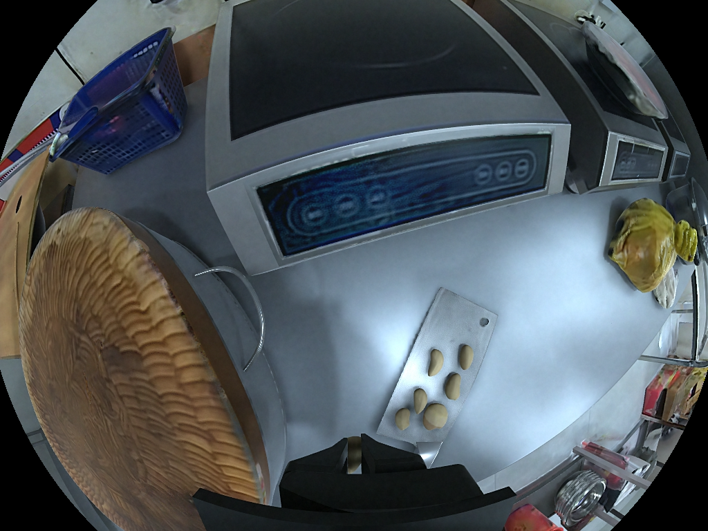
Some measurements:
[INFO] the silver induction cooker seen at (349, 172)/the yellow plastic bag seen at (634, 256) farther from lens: yellow plastic bag
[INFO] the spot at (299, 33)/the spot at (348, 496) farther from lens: spot at (299, 33)
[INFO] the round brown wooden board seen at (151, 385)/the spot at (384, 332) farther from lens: spot at (384, 332)
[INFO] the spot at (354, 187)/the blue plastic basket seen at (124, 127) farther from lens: blue plastic basket seen at (124, 127)
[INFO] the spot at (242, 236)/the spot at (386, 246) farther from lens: spot at (386, 246)
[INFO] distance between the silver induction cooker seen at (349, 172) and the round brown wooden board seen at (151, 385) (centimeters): 23.1
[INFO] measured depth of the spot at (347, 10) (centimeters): 18.9
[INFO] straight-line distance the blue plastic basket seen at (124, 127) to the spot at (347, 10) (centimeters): 35.4
